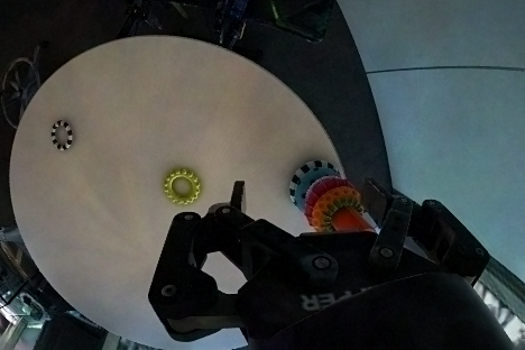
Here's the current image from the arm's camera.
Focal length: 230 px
Prompt: what sideways move puts the gripper in line with the green ring seen at (x=332, y=209)? Use millimeters. Digits only. Count right as positive.
Response: 72

Prompt: what sideways move puts the gripper in line with the magenta ring seen at (x=313, y=196)? Use millimeters. Digits only. Count right as positive.
Response: 51

Prompt: what sideways move puts the gripper in line with the yellow-green ring seen at (x=167, y=183)? Use millimeters. Digits only. Positive means right.
Response: -196

Prompt: what sideways move puts the gripper in line with the orange ring seen at (x=323, y=205)? Use millimeters. Digits only. Positive means right.
Response: 61

Prompt: what sideways move puts the gripper in line with the spot at (x=226, y=282)? Use millimeters. Digits only. Count right as positive.
Response: -107

Prompt: what sideways move puts the gripper in line with the spot at (x=122, y=143)? Use millimeters. Digits only. Positive means right.
Response: -281

